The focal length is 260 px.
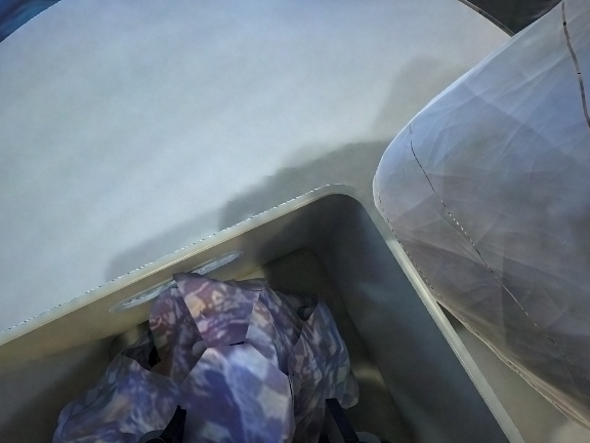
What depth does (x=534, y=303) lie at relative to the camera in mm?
192

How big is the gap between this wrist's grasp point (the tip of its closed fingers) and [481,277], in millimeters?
188

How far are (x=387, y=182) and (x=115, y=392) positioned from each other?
0.943ft

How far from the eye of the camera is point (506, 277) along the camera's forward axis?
198 millimetres

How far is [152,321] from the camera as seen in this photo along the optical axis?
0.20 meters

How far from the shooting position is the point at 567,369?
20.2 cm

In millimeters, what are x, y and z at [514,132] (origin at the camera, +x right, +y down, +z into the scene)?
(109, -45, 149)

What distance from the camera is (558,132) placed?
0.420 ft

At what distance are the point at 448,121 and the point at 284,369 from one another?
19.4 centimetres

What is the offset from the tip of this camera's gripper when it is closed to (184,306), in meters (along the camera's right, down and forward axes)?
(-0.054, -0.063, 0.001)

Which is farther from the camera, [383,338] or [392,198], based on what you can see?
[392,198]

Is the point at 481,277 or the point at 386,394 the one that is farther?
the point at 386,394

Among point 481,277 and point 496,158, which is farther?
point 481,277

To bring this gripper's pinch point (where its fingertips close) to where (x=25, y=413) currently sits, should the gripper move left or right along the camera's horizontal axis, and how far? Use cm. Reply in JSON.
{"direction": "left", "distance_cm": 17.2}

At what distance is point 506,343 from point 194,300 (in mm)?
256

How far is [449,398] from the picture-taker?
0.603 ft

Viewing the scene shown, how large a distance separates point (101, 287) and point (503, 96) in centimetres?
25.1

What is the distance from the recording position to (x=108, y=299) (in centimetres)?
15.0

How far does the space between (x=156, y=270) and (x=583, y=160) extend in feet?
0.68

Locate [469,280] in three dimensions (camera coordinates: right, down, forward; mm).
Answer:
(135, 48, 229)

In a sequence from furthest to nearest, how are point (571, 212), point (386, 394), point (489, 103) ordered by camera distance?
point (386, 394), point (489, 103), point (571, 212)

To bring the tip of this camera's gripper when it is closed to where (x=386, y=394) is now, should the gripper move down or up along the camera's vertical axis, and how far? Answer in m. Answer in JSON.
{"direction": "down", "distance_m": 0.063}

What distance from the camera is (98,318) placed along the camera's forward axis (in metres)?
0.18

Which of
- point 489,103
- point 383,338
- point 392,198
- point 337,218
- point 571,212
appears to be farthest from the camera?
point 392,198

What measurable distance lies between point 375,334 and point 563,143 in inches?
7.79

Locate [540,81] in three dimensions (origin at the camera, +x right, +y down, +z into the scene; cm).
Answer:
(11.1, -6.5, 13.7)

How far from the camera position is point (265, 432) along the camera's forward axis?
0.13 metres
